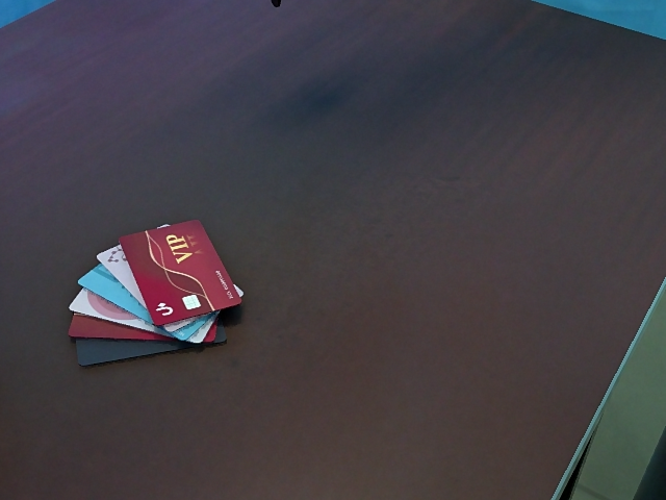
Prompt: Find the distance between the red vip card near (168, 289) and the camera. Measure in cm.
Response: The z-distance from the camera to the red vip card near (168, 289) is 56.3 centimetres.

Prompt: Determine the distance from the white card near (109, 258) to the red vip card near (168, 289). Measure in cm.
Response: As the crow flies, the white card near (109, 258) to the red vip card near (168, 289) is 5.0 centimetres.

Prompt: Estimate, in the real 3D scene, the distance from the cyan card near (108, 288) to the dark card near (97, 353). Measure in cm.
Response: The vector from the cyan card near (108, 288) to the dark card near (97, 353) has a length of 4.8 centimetres.

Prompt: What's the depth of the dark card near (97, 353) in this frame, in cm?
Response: From the look of it, the dark card near (97, 353) is 53.8 centimetres from the camera.

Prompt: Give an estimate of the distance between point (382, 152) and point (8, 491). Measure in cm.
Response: The Euclidean distance from point (382, 152) to point (8, 491) measures 37.0 centimetres.

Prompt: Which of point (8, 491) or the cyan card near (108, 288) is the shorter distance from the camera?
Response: Comparing point (8, 491) and the cyan card near (108, 288), the smaller distance from the camera belongs to point (8, 491).

